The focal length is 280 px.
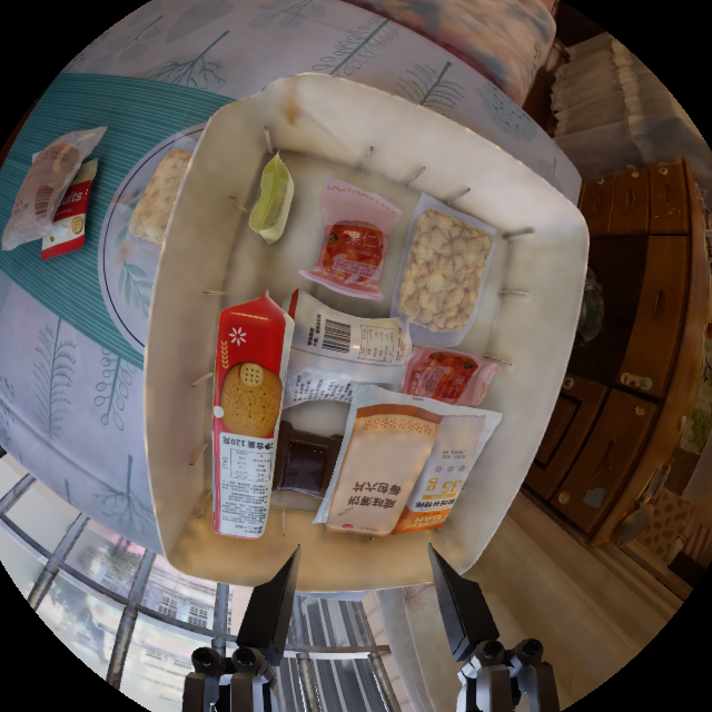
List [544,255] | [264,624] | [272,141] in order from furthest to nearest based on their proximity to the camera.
1. [544,255]
2. [272,141]
3. [264,624]

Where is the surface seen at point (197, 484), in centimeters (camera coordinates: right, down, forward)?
(-13.0, 10.5, 19.0)

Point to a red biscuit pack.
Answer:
[236, 417]

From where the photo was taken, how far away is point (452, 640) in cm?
6.0

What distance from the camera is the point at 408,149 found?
148 mm

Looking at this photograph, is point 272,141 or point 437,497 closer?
point 272,141

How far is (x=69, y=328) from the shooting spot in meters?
0.16

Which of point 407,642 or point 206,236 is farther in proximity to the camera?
point 407,642

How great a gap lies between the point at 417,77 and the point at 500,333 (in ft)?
0.87

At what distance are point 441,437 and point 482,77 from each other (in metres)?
0.38

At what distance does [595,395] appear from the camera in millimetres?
530

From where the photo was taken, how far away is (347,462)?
0.601 ft

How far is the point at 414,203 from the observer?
0.20m

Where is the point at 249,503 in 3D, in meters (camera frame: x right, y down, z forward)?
(-0.068, 0.095, 0.156)

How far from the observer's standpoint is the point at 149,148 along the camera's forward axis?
0.14 m

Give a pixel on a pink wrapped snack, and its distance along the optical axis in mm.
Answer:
[358,255], 175 mm

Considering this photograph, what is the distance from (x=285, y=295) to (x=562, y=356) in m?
0.20

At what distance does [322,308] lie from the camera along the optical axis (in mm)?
192

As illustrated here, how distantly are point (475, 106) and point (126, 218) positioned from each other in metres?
0.34

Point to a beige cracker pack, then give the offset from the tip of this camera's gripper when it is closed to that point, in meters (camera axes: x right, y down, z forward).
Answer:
[371,486], offset (0.007, 0.005, 0.080)
